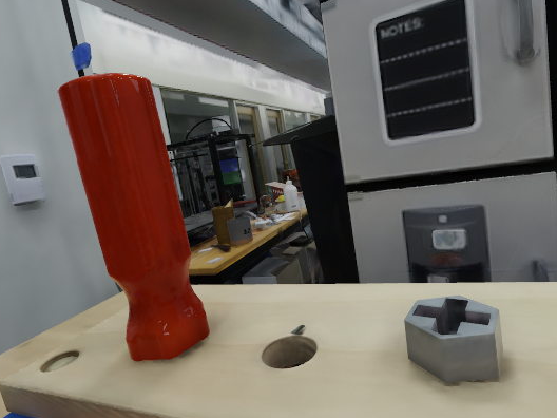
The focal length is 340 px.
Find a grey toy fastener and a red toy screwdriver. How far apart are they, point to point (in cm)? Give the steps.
Grey toy fastener: pixel (446, 326), depth ~ 8.1 cm
Red toy screwdriver: pixel (110, 160), depth ~ 8.8 cm
Offset across the image ~ 9.2 cm
Depth offset = 8.8 - 8.1 = 0.7 cm
Distance = sqrt(offset across the image**2 + depth offset**2) = sqrt(9.2**2 + 0.7**2) = 9.2 cm
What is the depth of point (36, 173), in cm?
82.6
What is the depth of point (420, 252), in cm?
52.6
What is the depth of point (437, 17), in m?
0.45
